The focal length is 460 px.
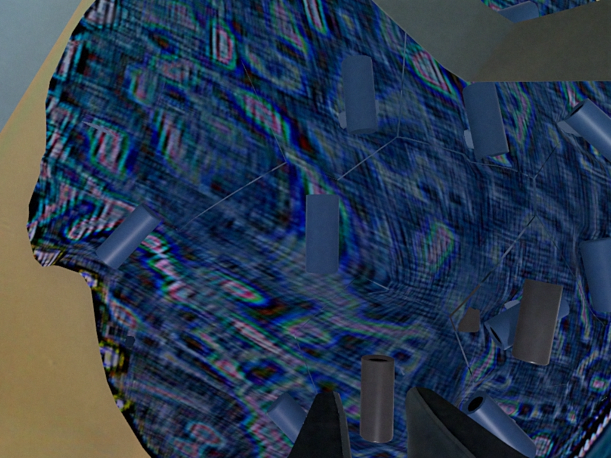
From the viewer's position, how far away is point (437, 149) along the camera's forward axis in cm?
12.5

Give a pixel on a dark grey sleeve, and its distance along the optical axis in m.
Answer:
(383, 386), 0.115 m

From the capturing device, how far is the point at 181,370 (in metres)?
0.15

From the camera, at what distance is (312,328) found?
0.13m

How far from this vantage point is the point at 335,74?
0.13 m

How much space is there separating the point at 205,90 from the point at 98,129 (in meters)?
0.04

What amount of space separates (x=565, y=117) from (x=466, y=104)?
39mm

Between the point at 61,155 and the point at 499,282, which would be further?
the point at 61,155

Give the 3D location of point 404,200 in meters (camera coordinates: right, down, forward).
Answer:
(0.026, -0.008, 0.120)

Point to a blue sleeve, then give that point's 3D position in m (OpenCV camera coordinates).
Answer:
[588, 115], at (0.083, -0.033, 0.135)

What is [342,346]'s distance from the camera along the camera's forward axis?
126mm

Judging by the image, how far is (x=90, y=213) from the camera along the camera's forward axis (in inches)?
5.68

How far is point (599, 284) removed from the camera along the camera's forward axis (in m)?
0.13

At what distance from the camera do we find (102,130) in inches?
5.53

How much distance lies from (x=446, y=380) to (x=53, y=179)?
0.13m

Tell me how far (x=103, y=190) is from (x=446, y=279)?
0.10 m

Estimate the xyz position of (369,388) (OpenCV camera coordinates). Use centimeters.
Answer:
(1.6, 4.0, 11.5)

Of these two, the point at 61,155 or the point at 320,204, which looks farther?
the point at 61,155
